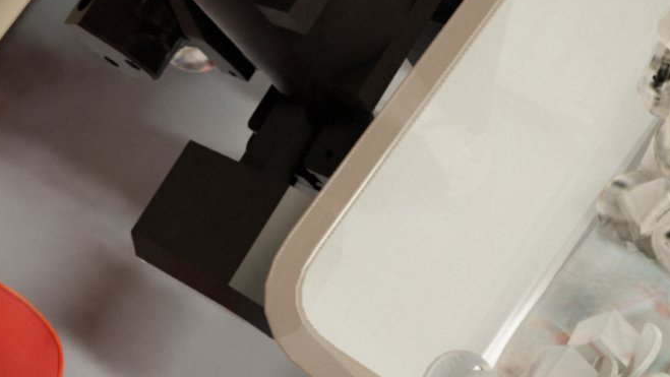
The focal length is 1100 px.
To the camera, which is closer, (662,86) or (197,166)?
(197,166)

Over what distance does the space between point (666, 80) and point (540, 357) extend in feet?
0.41

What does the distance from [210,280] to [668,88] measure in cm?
20.7

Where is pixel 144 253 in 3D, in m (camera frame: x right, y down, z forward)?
(-0.057, 0.020, 0.331)

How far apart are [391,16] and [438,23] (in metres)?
0.05

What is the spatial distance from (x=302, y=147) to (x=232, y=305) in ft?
0.18

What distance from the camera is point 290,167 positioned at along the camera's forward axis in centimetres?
33.6

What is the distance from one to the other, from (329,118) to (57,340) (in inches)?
4.58

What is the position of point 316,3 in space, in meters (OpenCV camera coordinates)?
(-0.005, -0.048, 0.285)

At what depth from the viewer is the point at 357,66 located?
0.32 metres

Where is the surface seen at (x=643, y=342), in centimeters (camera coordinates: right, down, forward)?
(10.2, 5.1, 36.9)

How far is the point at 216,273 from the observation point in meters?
0.31

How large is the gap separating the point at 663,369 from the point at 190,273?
17.3 centimetres

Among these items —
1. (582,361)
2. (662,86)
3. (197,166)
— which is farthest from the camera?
(662,86)

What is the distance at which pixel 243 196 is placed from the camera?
31.8 cm

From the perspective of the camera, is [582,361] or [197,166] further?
[582,361]

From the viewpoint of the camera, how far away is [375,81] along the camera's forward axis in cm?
31.5

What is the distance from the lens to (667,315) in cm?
39.1

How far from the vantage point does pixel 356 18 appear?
11.88 inches

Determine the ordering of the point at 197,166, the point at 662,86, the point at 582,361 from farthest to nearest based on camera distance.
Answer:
the point at 662,86 → the point at 582,361 → the point at 197,166

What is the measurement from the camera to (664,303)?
15.51 inches

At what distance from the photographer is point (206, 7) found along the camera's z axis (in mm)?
297
